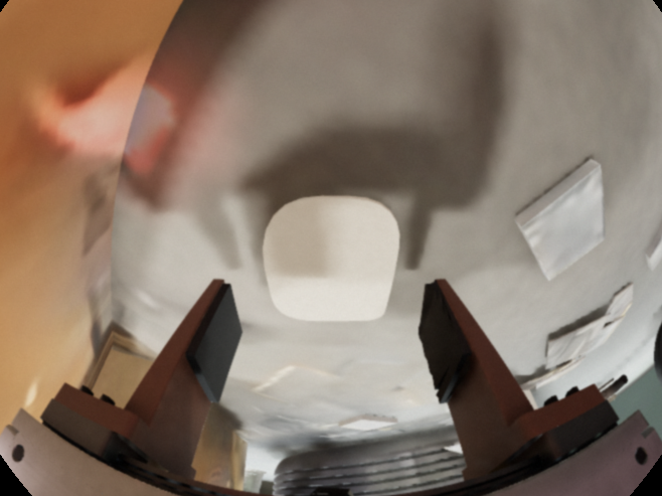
is the flat grey slab at 574,199 more right than the gripper fingers
yes
How far left or right of the fingertips is point 301,242? Round it.
That's 0.01m left.
left/right distance from the fingertips to point 384,231
Round it.
About 0.02m right, I think.
In this image, is point 347,481 less than 0.8m from the tips of the fingers?
yes
